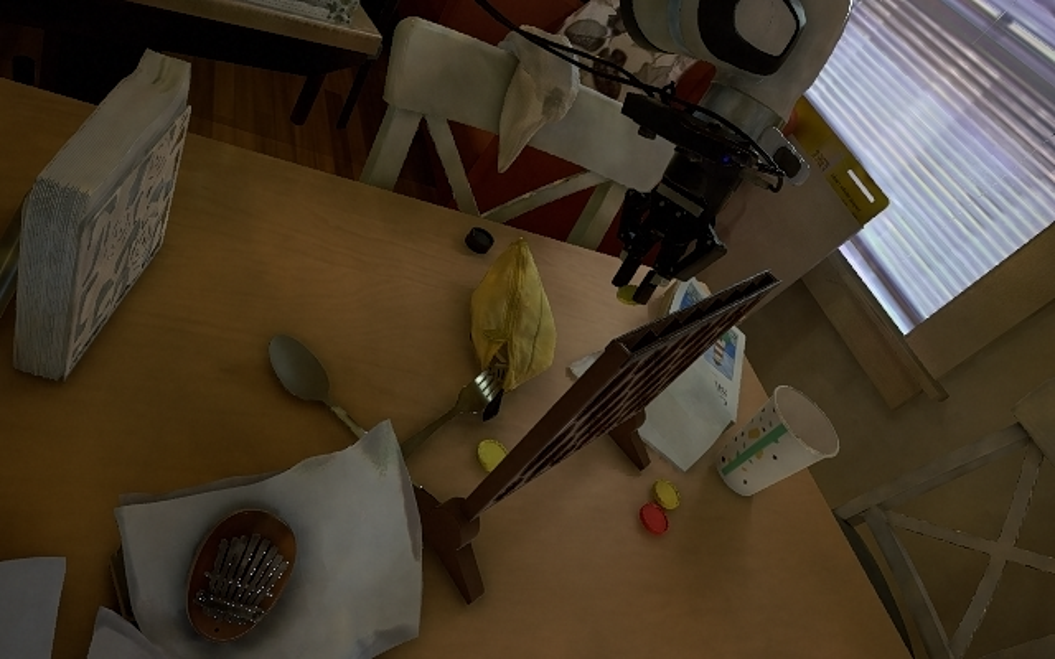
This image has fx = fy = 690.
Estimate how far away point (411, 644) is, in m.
0.468
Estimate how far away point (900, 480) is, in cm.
130.8
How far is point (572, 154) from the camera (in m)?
0.927
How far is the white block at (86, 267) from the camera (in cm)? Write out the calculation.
Actual size ~ 19.8 cm
Edges: (62, 377), (129, 77)
Size in the image = sqrt((129 - 62)**2 + (377 - 77)**2) = 307 px
Depth = focal length * actual size / size in the image = 690 * 19.8 / 307 = 44.5 cm
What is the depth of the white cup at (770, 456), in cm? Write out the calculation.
Actual size ~ 13.1 cm
Edges: (735, 492), (819, 408)
Size in the image = sqrt((819 - 735)**2 + (492 - 408)**2) = 119 px
Depth = focal length * actual size / size in the image = 690 * 13.1 / 119 = 76.0 cm
